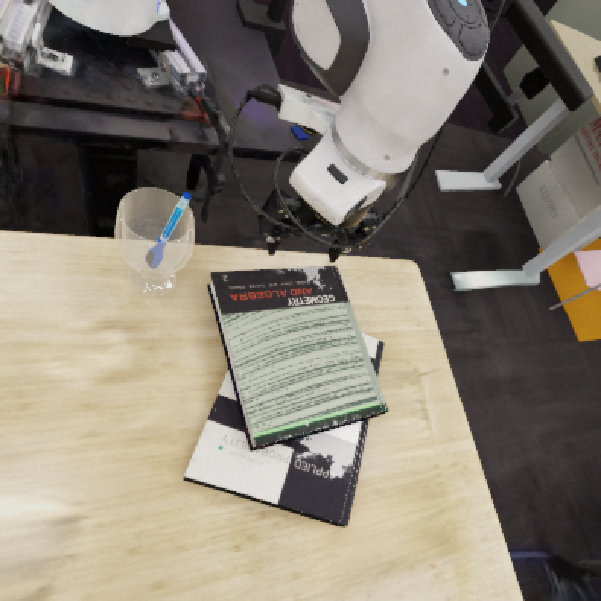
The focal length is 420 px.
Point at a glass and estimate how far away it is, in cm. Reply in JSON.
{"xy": [148, 224], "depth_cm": 52.9}
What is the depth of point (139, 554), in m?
0.454
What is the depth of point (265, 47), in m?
0.819
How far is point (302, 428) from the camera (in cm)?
52.7
